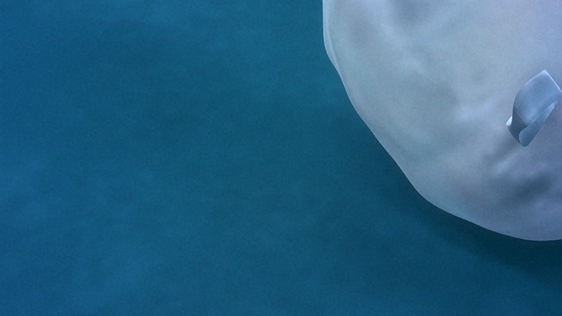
The spot at [260, 114] is how far from the camera, in cm? Format: JSON

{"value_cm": 60.7}

Between the spot at [319, 192] and the spot at [190, 13], how far is it, in cm? Format: JSON

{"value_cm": 9.1}

Report the depth value at the spot at [386, 124]. (Unit: cm) Format: JSON

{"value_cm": 54.1}

What is the depth value of the spot at [319, 192], in cm? Format: JSON

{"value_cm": 58.2}

Measured from the camera, is the spot at [98, 308] farther than the spot at [190, 13]? Format: JSON

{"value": false}

Not the pixel distance, the real one: how far is the spot at [260, 114] from the spot at [386, 124], in cm? Format: JSON

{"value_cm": 7.5}

